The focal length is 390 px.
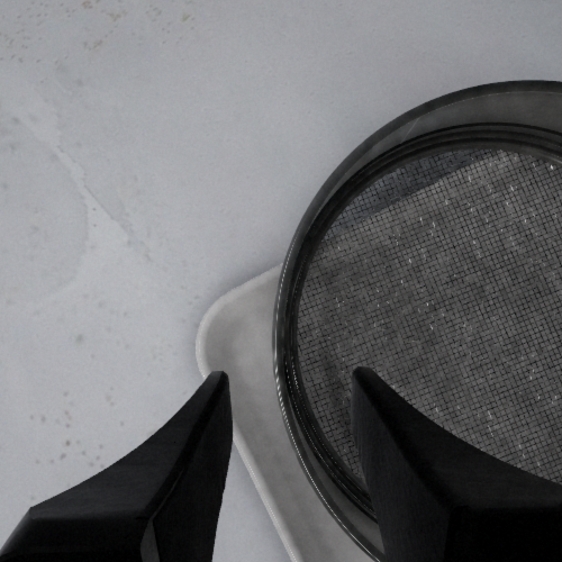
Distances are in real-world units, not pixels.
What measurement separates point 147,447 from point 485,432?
17.3 centimetres

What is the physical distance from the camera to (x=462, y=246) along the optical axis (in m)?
0.204

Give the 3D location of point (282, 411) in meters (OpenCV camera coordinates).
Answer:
(0.001, 0.048, 0.143)

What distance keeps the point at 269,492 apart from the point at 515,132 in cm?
20.5

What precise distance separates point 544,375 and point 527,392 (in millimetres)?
14

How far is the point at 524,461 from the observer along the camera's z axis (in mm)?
188

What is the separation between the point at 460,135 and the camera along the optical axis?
186mm

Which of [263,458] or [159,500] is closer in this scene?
[159,500]

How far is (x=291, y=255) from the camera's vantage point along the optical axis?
147 millimetres

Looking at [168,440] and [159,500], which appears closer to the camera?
[159,500]

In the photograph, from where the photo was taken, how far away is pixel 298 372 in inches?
7.15

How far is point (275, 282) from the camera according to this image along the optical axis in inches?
7.61

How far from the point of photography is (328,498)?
0.141 metres

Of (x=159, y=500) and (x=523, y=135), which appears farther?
(x=523, y=135)

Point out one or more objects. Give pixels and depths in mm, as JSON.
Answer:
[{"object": "silver metal sieve", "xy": [534, 110], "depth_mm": 169}]

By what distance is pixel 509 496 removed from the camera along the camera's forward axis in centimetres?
5.8

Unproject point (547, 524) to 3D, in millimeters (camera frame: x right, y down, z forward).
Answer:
(37, 33, 53)

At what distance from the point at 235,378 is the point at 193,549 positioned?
0.119 m
